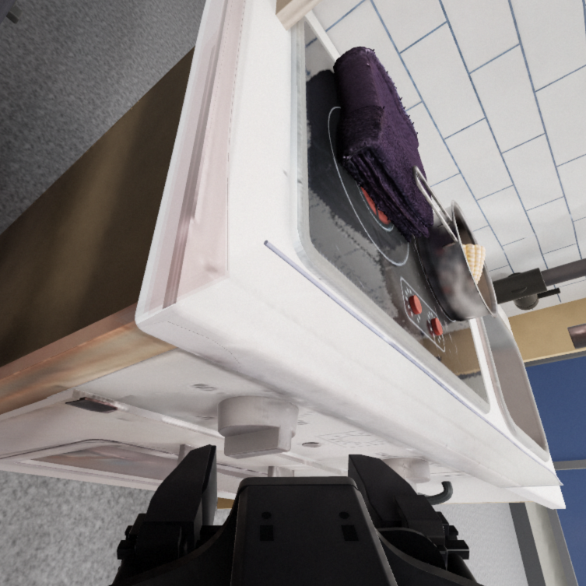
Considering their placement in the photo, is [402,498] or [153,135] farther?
[153,135]

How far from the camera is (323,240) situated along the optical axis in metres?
0.184

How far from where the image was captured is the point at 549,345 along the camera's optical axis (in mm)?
644

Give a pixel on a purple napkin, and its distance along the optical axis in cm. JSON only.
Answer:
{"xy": [370, 99], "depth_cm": 25.2}

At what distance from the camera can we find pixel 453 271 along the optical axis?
0.305 m

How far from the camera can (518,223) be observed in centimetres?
50.4

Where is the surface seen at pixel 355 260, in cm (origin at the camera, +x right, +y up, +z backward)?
(3.0, 1.6, -20.8)

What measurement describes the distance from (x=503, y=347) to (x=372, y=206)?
18.95 inches

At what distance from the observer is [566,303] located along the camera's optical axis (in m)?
0.658

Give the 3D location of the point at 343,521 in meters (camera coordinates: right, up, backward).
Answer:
(0.010, -0.046, -0.082)

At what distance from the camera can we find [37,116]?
2.686 ft

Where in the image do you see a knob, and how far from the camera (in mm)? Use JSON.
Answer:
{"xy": [244, 424], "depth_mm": 187}

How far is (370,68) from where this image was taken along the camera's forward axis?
10.38 inches

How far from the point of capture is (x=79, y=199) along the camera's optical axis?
1.138 ft

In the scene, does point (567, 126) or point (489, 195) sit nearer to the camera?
point (567, 126)

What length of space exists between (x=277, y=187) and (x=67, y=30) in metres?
1.112

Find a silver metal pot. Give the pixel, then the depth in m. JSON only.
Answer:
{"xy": [451, 234], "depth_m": 0.293}

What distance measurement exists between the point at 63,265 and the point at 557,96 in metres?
0.426

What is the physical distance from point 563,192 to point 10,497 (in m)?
0.822

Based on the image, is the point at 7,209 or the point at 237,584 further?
the point at 7,209
